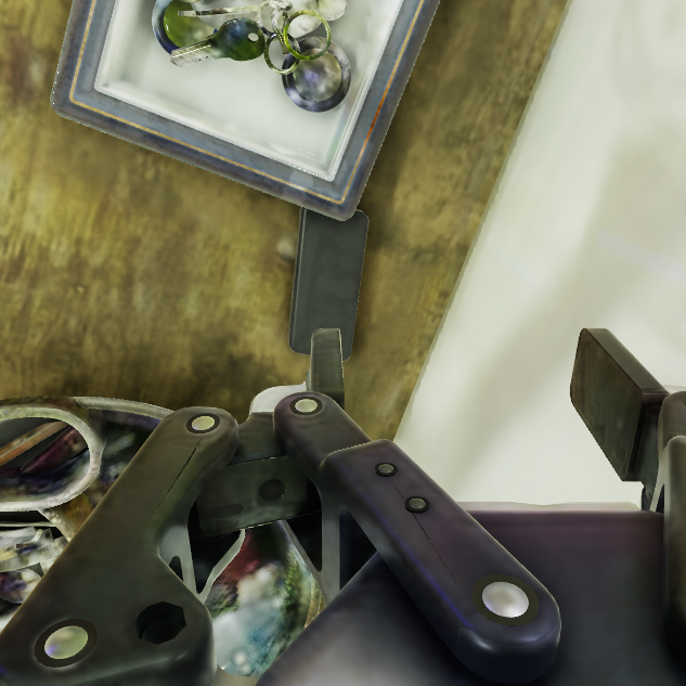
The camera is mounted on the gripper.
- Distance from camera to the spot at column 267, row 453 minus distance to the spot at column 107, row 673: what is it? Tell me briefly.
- Looks like 47mm.
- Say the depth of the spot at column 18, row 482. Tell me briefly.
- Roughly 383mm.
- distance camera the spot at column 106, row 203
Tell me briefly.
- Roughly 361mm.
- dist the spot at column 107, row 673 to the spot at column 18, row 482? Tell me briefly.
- Around 361mm.
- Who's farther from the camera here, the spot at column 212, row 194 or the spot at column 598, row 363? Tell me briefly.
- The spot at column 212, row 194.
